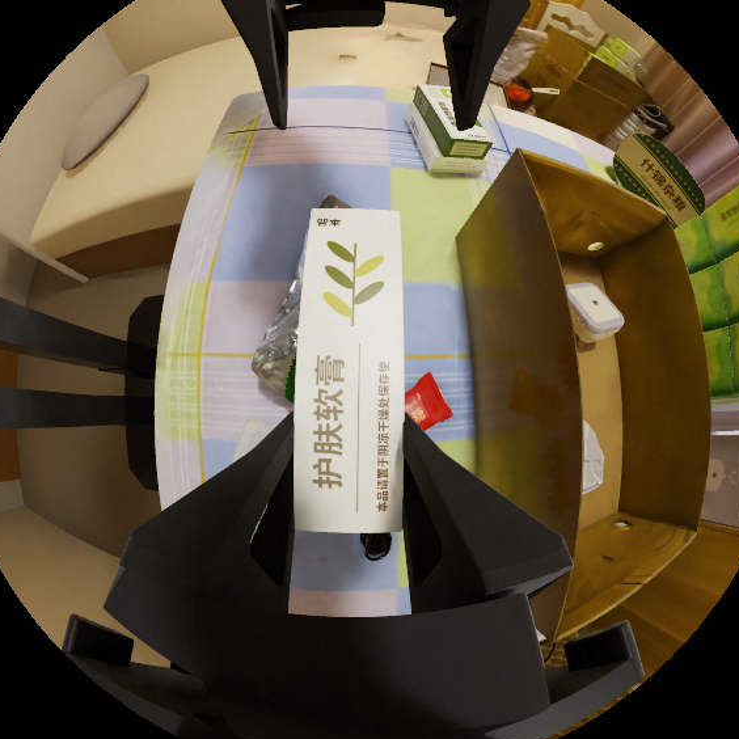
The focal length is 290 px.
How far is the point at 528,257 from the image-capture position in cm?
15.8

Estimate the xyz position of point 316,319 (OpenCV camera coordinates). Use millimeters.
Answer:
(-18, -17, 100)

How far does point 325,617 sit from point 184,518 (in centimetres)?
3.3

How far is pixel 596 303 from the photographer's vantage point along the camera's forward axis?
228 millimetres

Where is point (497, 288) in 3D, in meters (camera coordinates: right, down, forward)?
(0.097, -0.060, 0.203)

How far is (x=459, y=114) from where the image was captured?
0.315 ft

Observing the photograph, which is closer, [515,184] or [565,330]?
[565,330]

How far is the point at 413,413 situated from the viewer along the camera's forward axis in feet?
0.741

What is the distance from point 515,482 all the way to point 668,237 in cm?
29.4

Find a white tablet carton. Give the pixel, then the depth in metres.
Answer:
(452,167), 0.269 metres

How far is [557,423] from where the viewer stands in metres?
0.142

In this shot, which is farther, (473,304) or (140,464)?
(140,464)

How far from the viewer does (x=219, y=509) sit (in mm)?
48

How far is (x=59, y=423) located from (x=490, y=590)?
18.00 inches

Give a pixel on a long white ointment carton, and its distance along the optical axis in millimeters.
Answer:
(354, 443), 95 millimeters

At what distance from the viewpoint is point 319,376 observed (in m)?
0.097

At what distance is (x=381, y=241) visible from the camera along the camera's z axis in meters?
0.106

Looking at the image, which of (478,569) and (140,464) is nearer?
(478,569)

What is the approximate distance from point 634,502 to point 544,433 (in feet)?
0.824
